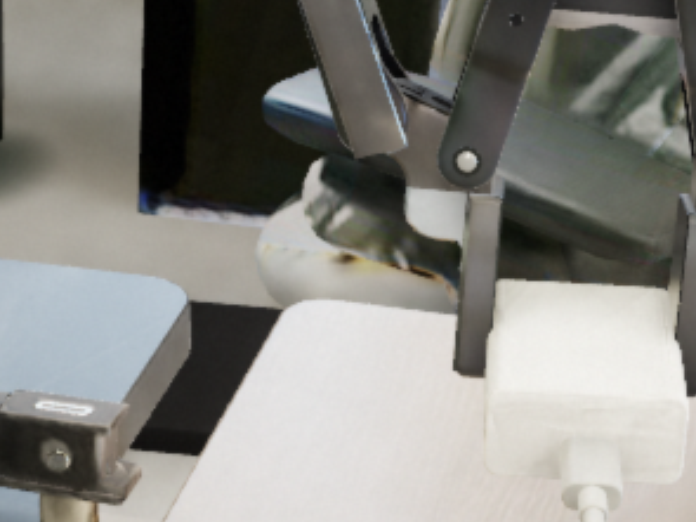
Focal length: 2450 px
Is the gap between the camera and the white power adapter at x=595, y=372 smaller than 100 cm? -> yes
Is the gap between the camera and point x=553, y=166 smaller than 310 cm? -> yes
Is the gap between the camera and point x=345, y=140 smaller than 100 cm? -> yes
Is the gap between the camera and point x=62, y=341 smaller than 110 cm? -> yes
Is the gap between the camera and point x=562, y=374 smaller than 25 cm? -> no
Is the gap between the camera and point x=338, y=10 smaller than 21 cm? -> no
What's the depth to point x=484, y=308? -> Point x=484, y=308 sits about 48 cm away.
